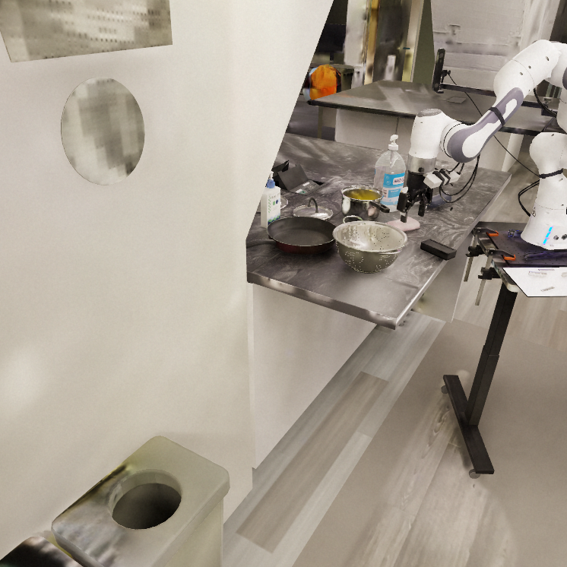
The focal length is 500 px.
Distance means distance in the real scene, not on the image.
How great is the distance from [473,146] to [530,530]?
1.575 metres

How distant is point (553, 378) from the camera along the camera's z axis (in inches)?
111.25

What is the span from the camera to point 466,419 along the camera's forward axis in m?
2.387

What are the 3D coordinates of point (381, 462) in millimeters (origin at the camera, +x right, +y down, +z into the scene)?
(463, 841, 2276)

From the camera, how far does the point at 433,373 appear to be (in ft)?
9.353

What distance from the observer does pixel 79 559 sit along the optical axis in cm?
112.0

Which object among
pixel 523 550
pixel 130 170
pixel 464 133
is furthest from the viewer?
pixel 523 550

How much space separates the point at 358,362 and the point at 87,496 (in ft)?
6.392

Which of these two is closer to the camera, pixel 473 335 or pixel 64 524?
pixel 64 524

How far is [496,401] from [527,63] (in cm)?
179.7

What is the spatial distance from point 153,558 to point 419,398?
6.208 feet

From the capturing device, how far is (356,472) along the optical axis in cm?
222.5

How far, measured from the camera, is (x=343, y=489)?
214.4 cm

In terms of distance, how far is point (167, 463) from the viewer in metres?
1.315

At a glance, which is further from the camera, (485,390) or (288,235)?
(485,390)

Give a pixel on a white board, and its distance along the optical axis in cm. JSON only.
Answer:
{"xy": [553, 277], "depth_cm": 175.1}

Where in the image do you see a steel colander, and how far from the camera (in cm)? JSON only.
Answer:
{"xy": [366, 254], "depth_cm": 157.0}

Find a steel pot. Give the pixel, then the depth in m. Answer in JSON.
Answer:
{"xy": [369, 208], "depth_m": 1.994}

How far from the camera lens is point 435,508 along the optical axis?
6.750ft

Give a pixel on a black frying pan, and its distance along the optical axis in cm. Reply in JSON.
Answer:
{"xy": [319, 233], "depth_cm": 192.7}

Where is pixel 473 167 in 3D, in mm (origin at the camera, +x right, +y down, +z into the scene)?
(1037, -628, 2736)
